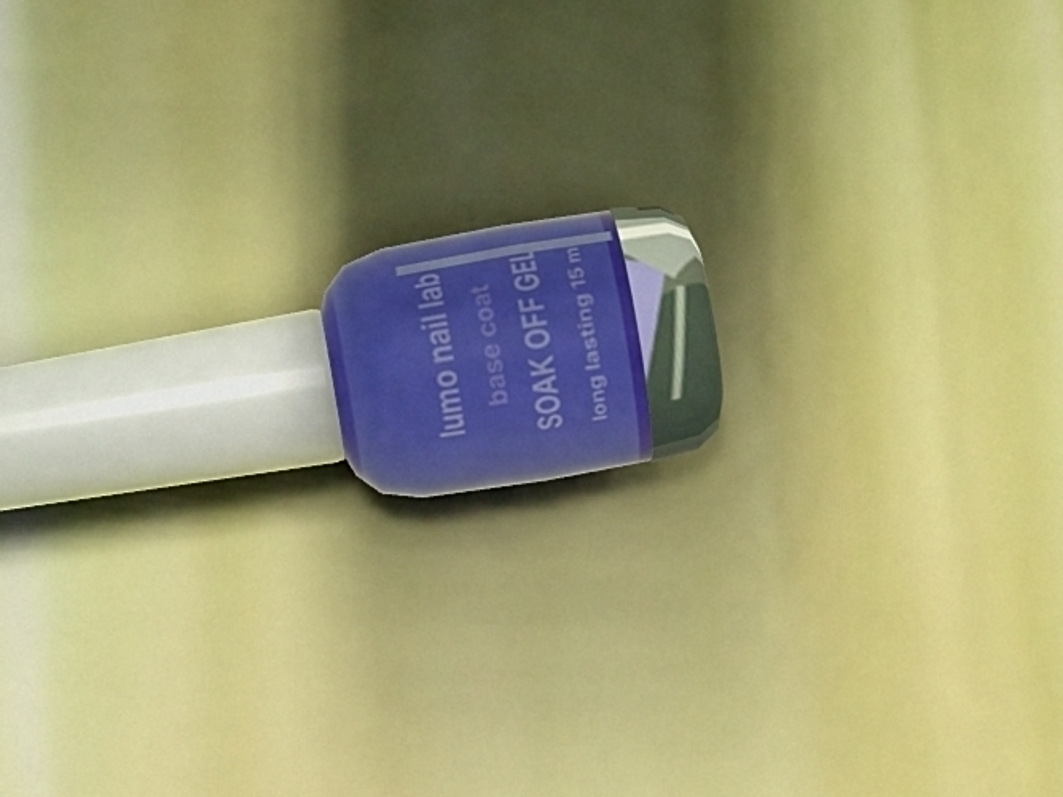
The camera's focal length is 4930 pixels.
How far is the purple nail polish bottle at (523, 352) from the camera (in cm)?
54.8
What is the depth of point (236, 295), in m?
0.571
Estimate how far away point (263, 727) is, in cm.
56.0
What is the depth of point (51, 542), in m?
0.563
